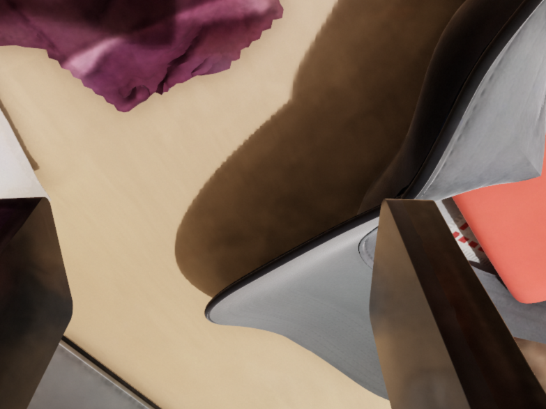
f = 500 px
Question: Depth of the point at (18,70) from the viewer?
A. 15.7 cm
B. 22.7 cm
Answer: A

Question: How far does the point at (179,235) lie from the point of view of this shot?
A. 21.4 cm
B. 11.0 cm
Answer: A

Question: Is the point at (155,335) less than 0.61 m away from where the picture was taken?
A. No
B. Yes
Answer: B

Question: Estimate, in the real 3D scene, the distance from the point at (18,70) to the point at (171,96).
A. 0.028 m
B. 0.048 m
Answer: B

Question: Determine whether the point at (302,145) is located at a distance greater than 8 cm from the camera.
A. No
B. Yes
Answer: B

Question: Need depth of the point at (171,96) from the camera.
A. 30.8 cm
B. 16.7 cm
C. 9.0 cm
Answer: B

